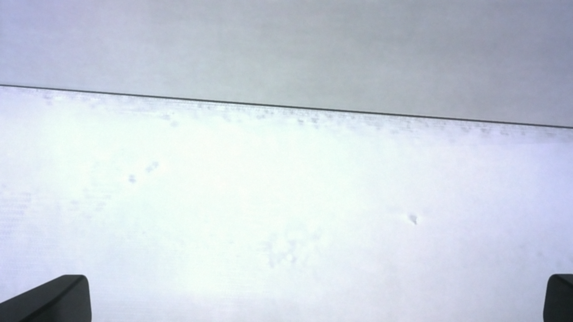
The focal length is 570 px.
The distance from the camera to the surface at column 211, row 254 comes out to 0.36 metres.
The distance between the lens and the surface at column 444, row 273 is 0.37 metres.
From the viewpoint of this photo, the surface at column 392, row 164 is 0.40 metres away.
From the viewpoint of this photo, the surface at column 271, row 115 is 0.41 metres away.
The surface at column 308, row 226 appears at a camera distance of 0.37 metres.
